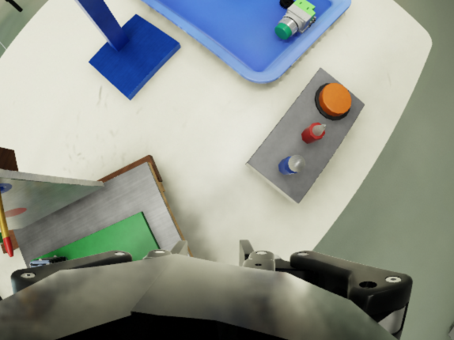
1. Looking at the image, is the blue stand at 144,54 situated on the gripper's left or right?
left
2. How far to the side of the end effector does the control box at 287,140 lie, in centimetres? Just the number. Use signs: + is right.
7.5
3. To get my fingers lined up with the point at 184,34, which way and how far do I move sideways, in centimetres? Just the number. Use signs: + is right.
-4.5
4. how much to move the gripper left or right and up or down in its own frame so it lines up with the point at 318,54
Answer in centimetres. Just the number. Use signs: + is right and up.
13.5, 21.5
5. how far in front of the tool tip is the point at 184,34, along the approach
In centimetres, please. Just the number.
12.9
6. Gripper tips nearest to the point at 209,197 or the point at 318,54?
point at 209,197
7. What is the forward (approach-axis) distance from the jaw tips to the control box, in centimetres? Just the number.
9.5
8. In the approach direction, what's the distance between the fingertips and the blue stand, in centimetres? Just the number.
11.8
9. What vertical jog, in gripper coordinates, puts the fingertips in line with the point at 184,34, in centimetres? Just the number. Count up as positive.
24.3
